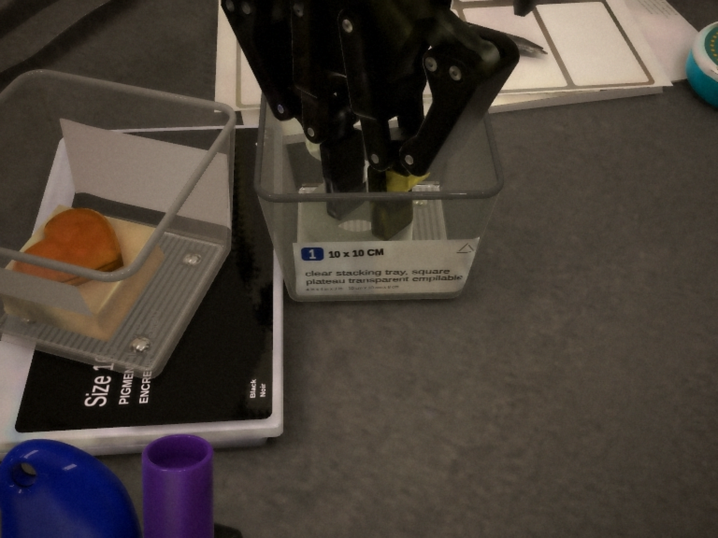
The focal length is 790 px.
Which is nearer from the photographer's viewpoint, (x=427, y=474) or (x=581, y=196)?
(x=427, y=474)

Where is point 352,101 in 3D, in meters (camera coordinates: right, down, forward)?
(-0.002, -0.065, 0.305)

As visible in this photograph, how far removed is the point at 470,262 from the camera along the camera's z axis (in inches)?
13.68

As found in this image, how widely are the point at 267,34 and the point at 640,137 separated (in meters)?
0.231

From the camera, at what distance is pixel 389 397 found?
1.108 ft

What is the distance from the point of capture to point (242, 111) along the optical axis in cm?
46.8

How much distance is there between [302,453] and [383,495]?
0.037 meters

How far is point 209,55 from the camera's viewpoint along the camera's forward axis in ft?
1.738

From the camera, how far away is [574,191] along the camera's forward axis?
1.397 ft

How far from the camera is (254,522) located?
0.300 meters

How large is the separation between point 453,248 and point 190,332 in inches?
4.66

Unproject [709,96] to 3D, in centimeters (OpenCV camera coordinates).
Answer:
(20.9, -10.3, 47.1)

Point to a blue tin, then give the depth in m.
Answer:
(701, 80), 0.471 m

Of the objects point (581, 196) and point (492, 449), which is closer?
point (492, 449)

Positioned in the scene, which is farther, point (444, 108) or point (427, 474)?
point (427, 474)

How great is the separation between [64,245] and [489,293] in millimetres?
193

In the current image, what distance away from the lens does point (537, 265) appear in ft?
1.273

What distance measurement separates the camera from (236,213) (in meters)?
0.388
